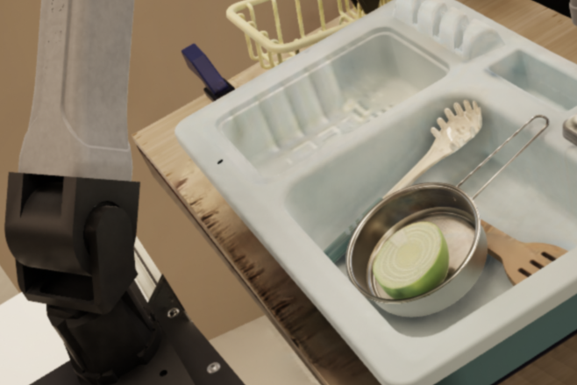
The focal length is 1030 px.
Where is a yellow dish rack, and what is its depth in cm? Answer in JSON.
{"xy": [271, 45], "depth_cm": 95.5}
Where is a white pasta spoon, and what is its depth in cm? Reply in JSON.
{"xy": [471, 117], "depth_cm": 78.2}
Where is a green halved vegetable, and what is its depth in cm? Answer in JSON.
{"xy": [416, 267], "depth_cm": 67.5}
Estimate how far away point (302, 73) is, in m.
0.897
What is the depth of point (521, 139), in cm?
73.7
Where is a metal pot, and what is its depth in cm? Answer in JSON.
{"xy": [388, 220], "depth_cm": 75.0}
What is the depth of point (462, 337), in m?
0.596
